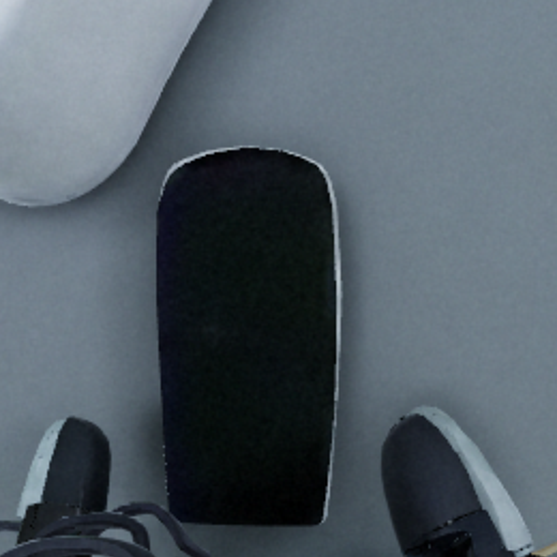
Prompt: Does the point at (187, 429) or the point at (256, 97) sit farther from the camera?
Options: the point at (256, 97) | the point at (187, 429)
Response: the point at (256, 97)

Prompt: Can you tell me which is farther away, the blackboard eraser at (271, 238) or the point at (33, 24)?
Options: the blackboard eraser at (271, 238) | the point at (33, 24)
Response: the blackboard eraser at (271, 238)

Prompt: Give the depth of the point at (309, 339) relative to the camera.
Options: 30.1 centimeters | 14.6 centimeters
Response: 14.6 centimeters

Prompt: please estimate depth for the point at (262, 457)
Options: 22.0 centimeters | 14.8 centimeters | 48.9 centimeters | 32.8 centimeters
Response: 14.8 centimeters

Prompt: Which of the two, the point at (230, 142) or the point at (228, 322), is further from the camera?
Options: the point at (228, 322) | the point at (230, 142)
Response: the point at (230, 142)

